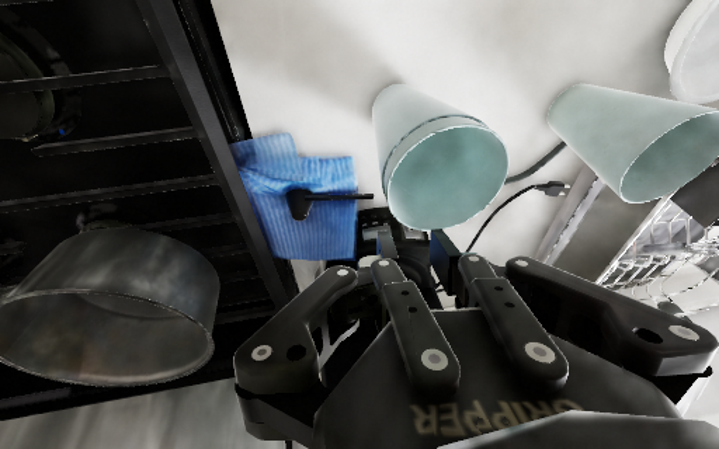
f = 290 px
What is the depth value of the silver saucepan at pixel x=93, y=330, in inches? about 14.2 inches
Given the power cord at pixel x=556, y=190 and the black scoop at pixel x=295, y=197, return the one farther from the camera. the power cord
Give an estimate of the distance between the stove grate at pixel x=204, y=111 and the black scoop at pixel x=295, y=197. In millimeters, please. about 127 millimeters
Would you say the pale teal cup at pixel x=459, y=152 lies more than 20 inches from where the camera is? nope
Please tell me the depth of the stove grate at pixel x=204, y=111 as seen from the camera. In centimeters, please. about 24.6 centimeters
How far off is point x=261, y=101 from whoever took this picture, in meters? about 0.283 meters
